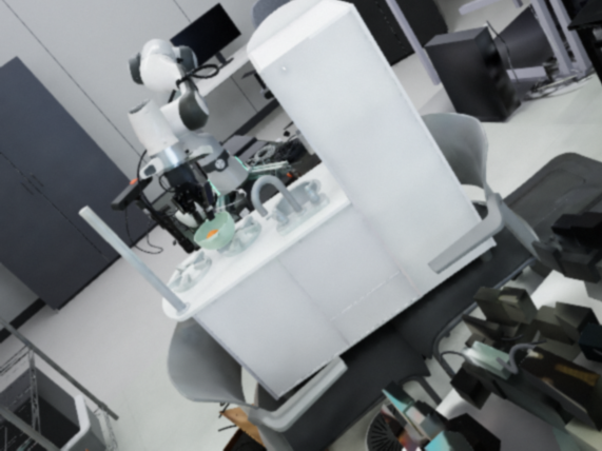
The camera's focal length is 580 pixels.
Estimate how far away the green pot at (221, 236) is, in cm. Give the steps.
Real size ≈ 11.4 cm
Edges: (201, 246), (231, 216)
Size in the image = √((231 - 201)² + (246 - 216)²) = 42 px
Depth = focal length · real size / size in the image = 580 · 11.4 / 42 = 157.4 cm
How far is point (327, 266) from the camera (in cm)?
150.8
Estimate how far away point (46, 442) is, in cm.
202.4
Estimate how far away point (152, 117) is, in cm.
148.1
